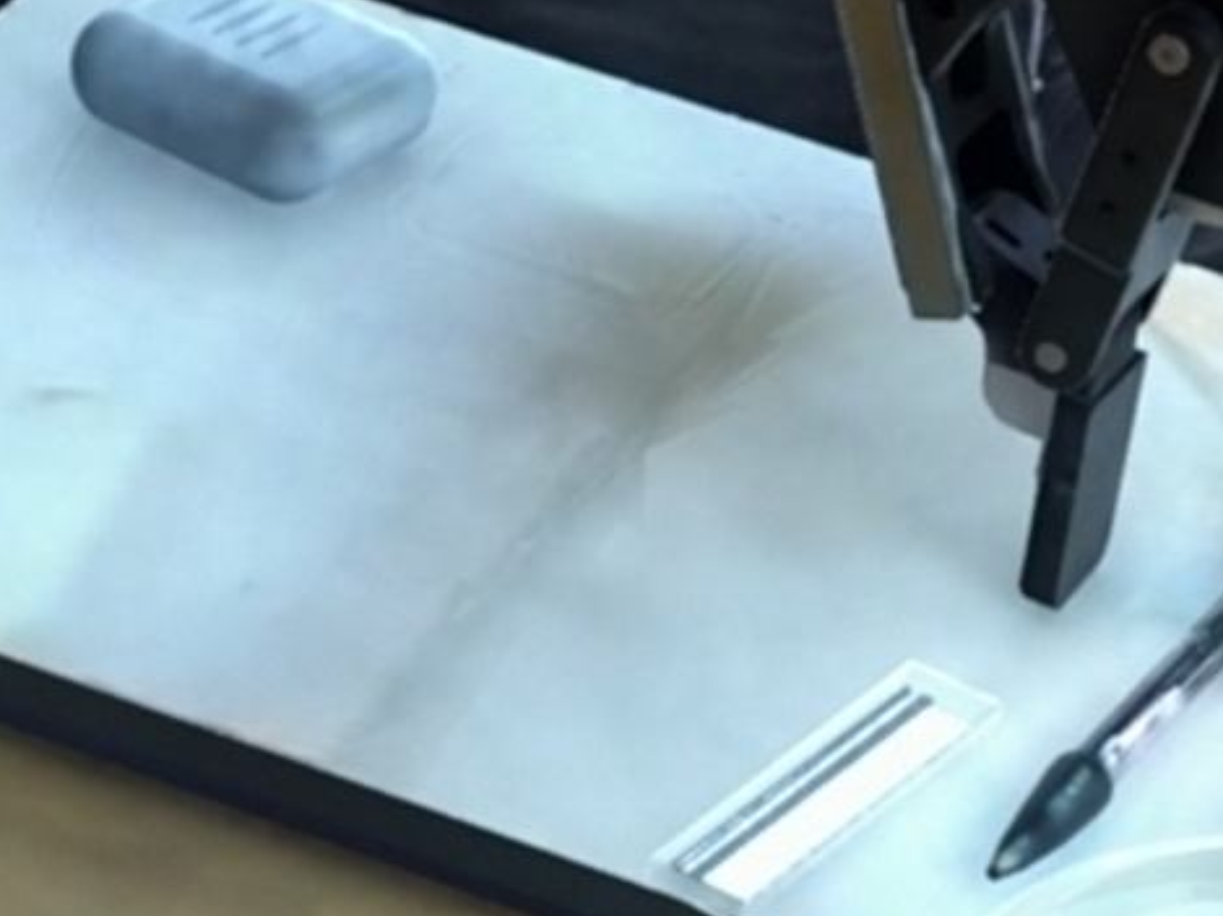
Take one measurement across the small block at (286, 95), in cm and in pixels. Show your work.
Actual size ≈ 5.3 cm
Endpoints: (104, 10), (401, 148)
Size in the image = √((401 - 104)² + (148 - 10)²) = 327 px
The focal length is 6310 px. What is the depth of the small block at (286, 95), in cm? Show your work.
Depth = focal length · actual size / size in the image = 6310 · 5.3 / 327 = 102.3 cm
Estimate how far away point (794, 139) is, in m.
1.057
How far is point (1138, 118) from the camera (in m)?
0.891
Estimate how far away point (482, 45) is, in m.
1.071
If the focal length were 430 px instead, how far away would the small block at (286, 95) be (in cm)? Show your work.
Depth = focal length · actual size / size in the image = 430 · 5.3 / 327 = 7.0 cm
